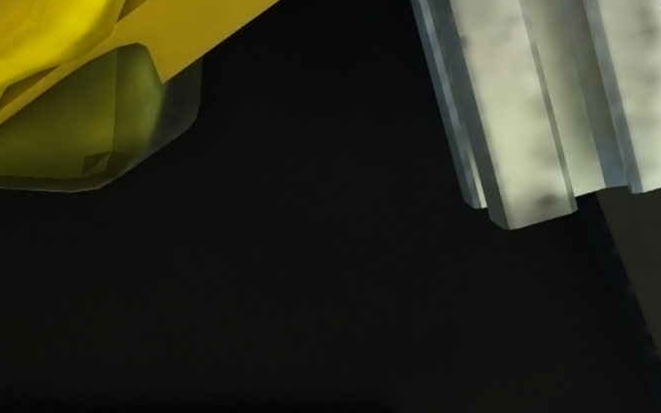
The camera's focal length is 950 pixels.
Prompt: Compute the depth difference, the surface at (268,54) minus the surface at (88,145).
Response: roughly 6.0 cm

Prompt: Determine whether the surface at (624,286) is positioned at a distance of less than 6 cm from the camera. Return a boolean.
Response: false

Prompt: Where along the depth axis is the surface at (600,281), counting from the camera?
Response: roughly 13.3 cm

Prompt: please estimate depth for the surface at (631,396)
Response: roughly 13.6 cm

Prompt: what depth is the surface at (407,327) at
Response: roughly 13.2 cm

